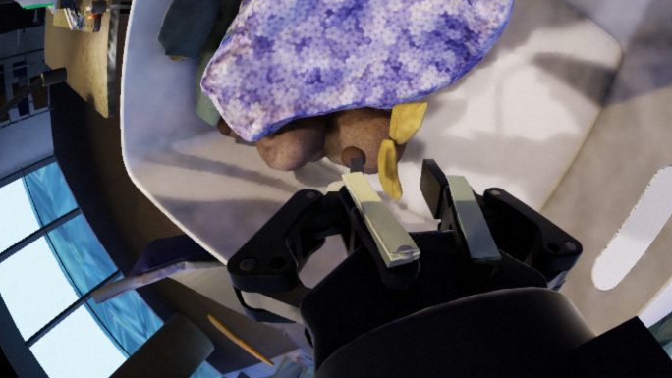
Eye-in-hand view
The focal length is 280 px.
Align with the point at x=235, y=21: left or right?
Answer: Left.
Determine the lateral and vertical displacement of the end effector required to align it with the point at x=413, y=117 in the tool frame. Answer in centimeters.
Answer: Right 1.6 cm, then up 3.3 cm.
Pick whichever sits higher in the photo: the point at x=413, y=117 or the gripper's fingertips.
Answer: The point at x=413, y=117.
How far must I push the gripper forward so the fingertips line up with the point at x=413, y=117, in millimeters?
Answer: 18 mm.
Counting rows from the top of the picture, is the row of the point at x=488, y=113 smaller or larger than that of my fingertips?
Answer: Smaller.
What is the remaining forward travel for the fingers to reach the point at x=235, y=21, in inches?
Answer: 0.8 in.
